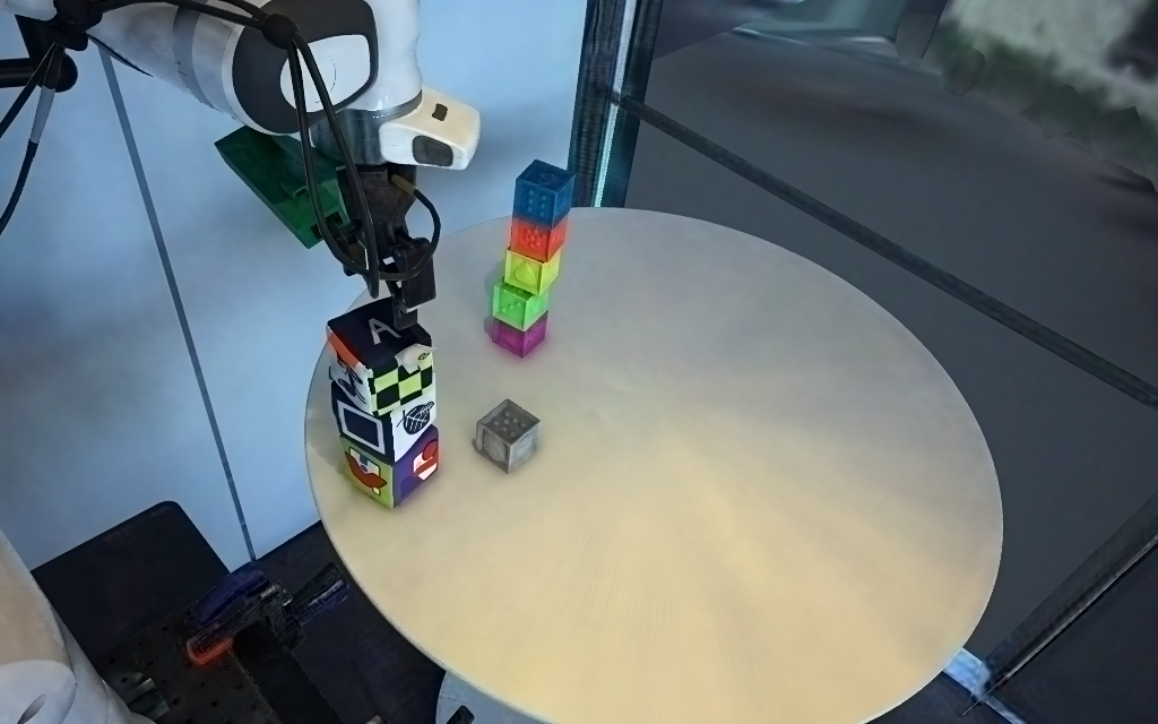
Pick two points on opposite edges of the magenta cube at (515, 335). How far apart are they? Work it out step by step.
Actual span: about 7.5 cm
Endpoints: (492, 339), (545, 332)
Span in pixels = sqrt((545 - 492)^2 + (339 - 332)^2) = 53 px
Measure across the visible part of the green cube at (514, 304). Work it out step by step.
Actual span: about 7.6 cm
Endpoints: (493, 300), (546, 310)
Span in pixels = sqrt((546 - 493)^2 + (310 - 300)^2) = 54 px
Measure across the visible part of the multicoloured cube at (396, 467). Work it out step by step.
Actual span: about 10.5 cm
Endpoints: (345, 474), (437, 463)
Span in pixels = sqrt((437 - 345)^2 + (474 - 463)^2) = 93 px
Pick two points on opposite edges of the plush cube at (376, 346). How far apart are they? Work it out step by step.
Actual span: about 10.5 cm
Endpoints: (358, 307), (404, 403)
Span in pixels = sqrt((404 - 358)^2 + (403 - 307)^2) = 106 px
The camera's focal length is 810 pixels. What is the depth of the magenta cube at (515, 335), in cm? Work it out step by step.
Distance = focal length * actual span / span in pixels = 810 * 7.5 / 53 = 114.6 cm
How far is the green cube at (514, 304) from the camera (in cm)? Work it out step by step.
Distance = focal length * actual span / span in pixels = 810 * 7.6 / 54 = 114.0 cm
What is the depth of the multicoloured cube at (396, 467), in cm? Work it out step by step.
Distance = focal length * actual span / span in pixels = 810 * 10.5 / 93 = 91.5 cm
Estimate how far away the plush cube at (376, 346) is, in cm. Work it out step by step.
Distance = focal length * actual span / span in pixels = 810 * 10.5 / 106 = 80.2 cm
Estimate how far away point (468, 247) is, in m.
1.29
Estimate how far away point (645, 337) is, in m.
1.18
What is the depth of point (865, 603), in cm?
90.8
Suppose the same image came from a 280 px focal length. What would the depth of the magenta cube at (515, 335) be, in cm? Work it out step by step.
Distance = focal length * actual span / span in pixels = 280 * 7.5 / 53 = 39.6 cm
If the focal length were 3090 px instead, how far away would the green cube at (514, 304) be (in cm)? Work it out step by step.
Distance = focal length * actual span / span in pixels = 3090 * 7.6 / 54 = 434.9 cm
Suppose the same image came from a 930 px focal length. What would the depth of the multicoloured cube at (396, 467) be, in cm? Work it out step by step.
Distance = focal length * actual span / span in pixels = 930 * 10.5 / 93 = 105.0 cm
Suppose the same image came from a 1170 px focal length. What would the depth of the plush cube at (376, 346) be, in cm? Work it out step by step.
Distance = focal length * actual span / span in pixels = 1170 * 10.5 / 106 = 115.9 cm
